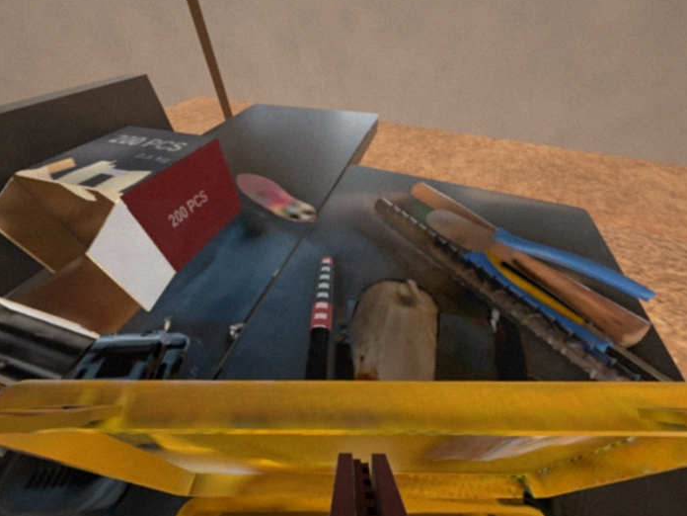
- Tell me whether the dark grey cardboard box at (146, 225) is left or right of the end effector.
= left
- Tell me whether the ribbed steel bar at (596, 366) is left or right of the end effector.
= right
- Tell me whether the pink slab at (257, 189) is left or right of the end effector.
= left
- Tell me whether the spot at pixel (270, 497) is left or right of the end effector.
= left
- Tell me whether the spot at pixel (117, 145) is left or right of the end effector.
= left
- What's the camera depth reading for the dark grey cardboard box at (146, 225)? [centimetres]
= 23.6
